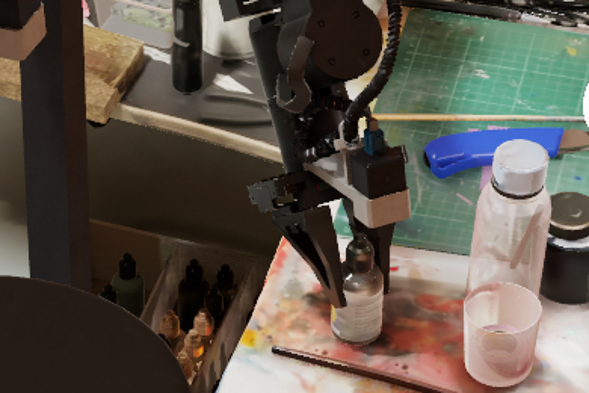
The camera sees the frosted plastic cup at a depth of 2.12 metres.
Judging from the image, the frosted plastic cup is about 0.07 metres long.
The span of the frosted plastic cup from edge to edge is 0.05 metres.
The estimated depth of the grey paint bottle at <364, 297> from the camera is 2.10 metres.
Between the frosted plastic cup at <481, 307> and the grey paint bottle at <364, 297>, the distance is 0.08 metres.
